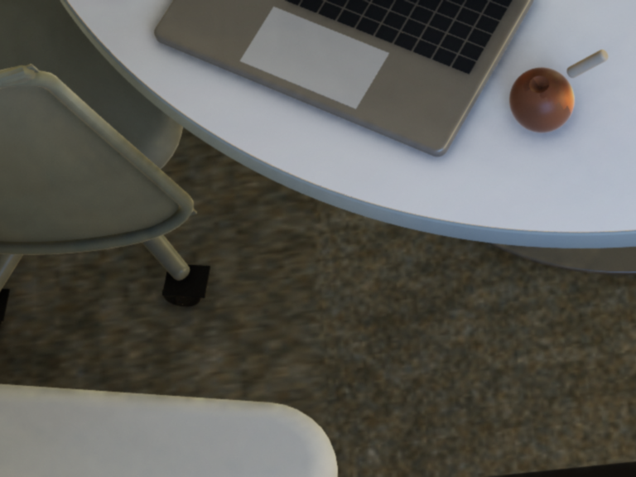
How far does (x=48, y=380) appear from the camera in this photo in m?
3.465

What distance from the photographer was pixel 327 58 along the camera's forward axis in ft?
9.030

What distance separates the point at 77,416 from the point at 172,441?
11.1 cm

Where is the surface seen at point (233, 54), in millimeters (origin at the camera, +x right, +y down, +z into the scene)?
(-86, -187, 2773)

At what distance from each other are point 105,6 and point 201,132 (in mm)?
189

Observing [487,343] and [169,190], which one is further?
[487,343]

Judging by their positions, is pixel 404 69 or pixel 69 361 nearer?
pixel 404 69

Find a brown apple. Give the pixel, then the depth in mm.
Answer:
(548, 99), 2642 mm

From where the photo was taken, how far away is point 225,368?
343.3 centimetres

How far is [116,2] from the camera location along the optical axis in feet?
9.326

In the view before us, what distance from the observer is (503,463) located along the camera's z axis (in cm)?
331.1

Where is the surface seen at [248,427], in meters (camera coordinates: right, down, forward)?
(-0.073, 0.199, 2.876)

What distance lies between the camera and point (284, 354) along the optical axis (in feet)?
11.249

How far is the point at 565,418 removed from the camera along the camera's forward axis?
3326 millimetres

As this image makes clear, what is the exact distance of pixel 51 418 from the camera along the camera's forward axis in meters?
2.917

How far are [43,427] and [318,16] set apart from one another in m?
0.535

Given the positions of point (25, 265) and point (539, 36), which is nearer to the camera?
point (539, 36)

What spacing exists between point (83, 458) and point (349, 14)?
21.68 inches
